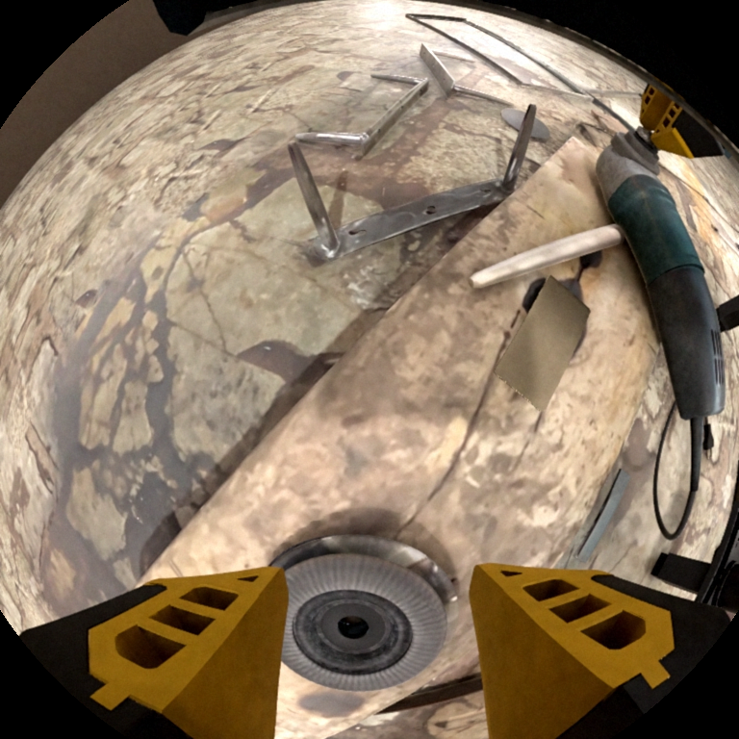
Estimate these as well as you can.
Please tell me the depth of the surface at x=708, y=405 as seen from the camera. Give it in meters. 0.115 meters, roughly.
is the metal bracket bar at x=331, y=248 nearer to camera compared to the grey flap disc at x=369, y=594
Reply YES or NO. NO
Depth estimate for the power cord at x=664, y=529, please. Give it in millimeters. 169 millimeters from the camera.
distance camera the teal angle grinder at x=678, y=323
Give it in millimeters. About 138 millimeters.
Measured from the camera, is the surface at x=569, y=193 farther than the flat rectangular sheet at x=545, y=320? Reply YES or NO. YES
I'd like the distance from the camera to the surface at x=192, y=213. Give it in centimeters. Somewhere near 37.6 centimeters.
